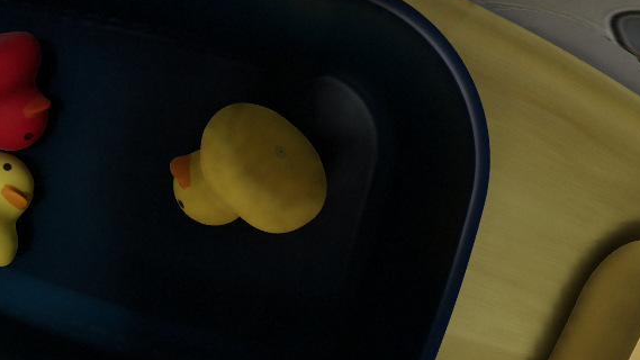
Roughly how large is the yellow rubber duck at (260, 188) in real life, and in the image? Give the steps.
True size ~ 4.2 cm
Edge pixels: (202, 134), (301, 226)
Size in pixels = sqrt((301 - 202)**2 + (226 - 134)**2) = 135 px
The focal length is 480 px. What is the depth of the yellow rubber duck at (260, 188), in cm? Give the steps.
Depth = focal length * true size / size in pixels = 480 * 4.2 / 135 = 14.9 cm
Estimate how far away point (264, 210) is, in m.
0.14
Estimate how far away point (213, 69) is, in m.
0.18
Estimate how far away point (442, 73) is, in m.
0.13
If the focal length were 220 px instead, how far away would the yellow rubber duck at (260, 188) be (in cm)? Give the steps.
Depth = focal length * true size / size in pixels = 220 * 4.2 / 135 = 6.8 cm
